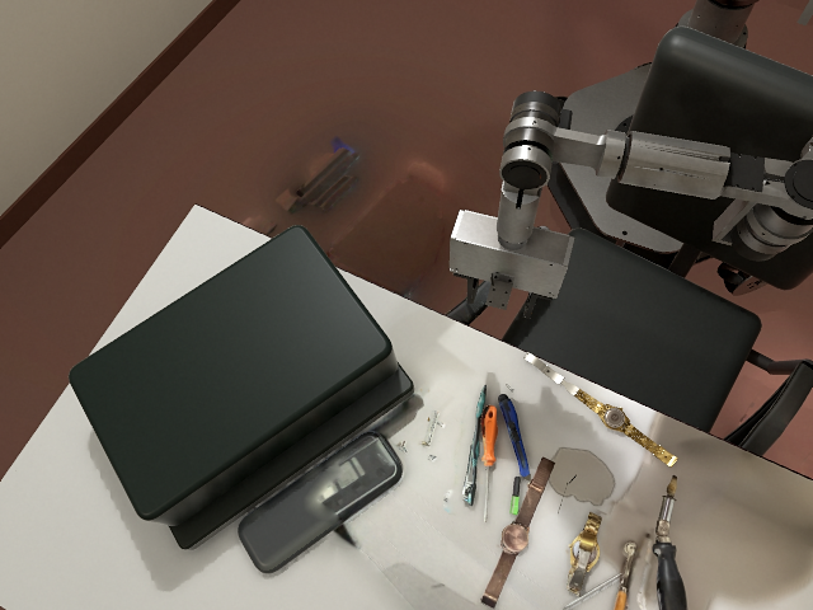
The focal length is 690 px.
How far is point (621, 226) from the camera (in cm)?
167.3
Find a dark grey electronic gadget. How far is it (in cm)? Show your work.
Position in the image: (319, 511)
Opposite edges: (247, 553), (392, 450)
Size in pixels = √((392 - 247)² + (553 - 450)²) = 178 px
Physical size ≈ 25.7 cm
Distance = focal length · physical size / size in pixels = 690 · 25.7 / 178 = 99.6 cm
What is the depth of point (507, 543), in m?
0.985
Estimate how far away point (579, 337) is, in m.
1.413
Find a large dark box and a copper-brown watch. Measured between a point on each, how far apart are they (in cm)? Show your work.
Large dark box: pixel (247, 337), depth ≈ 100.7 cm
Copper-brown watch: pixel (511, 536), depth ≈ 98.7 cm
Gap in the image plane ≈ 48.0 cm
Depth gap = 100.7 - 98.7 = 2.0 cm
Distance = √(gap in the image plane² + depth gap²) = √(48.0² + 2.0²) = 48.0 cm
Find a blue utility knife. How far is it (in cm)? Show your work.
Position in the image: (524, 464)
Opposite edges: (503, 394), (529, 481)
Size in pixels = √((529 - 503)² + (481 - 394)²) = 91 px
Physical size ≈ 13.6 cm
Distance = focal length · physical size / size in pixels = 690 · 13.6 / 91 = 103.1 cm
